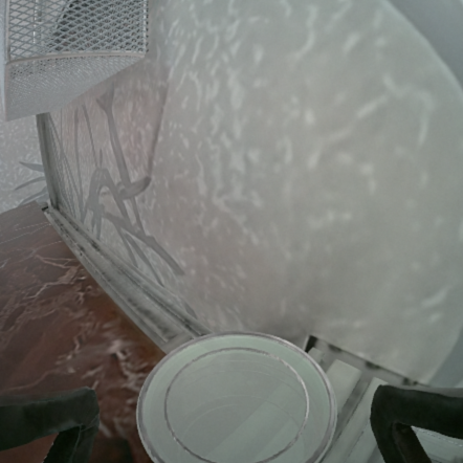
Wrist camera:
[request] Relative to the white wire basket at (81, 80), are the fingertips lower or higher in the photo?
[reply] Lower.
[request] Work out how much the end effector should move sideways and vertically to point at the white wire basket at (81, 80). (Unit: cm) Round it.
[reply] 14cm left; 20cm up.
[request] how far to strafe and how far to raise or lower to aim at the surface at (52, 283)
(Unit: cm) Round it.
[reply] 19cm left; 1cm up.
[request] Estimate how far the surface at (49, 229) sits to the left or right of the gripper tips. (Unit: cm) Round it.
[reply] 30cm left.
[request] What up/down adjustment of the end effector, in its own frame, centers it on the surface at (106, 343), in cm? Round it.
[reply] 2cm down.
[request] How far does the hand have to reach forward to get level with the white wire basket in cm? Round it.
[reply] 12cm.
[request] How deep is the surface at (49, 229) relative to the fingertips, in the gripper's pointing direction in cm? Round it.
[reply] 31cm.
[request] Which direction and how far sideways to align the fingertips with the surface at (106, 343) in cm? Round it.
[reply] 9cm left.
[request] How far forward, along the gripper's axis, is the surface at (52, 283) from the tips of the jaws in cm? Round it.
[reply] 18cm.
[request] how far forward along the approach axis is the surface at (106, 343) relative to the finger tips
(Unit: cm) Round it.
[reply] 11cm.
